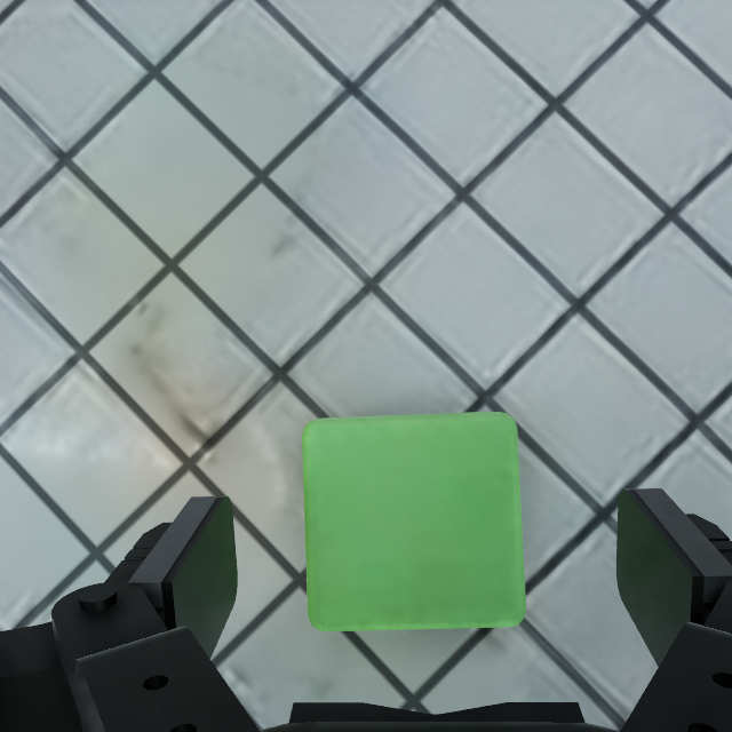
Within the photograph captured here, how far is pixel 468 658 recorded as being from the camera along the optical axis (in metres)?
0.222

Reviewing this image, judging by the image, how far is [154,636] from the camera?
87 millimetres

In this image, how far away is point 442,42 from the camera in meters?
0.233

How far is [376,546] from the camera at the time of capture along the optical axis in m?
0.174

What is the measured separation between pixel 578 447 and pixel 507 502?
59 millimetres

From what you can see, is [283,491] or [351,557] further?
[283,491]

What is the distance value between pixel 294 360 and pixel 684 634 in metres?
0.160

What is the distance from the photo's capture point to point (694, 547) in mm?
116

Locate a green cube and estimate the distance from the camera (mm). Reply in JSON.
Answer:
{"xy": [405, 530], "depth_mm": 174}

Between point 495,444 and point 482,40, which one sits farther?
point 482,40

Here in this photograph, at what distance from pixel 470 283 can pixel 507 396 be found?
0.035 m

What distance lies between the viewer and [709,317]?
0.224m

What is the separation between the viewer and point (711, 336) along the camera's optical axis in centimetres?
22.4

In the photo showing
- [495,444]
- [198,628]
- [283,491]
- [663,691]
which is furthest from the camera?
[283,491]

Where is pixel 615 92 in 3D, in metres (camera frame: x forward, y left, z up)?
(0.229, -0.074, 0.082)

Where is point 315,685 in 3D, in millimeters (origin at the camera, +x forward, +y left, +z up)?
(223, 15, -93)

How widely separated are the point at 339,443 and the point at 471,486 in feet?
0.103

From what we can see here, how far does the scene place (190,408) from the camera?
23.0 cm
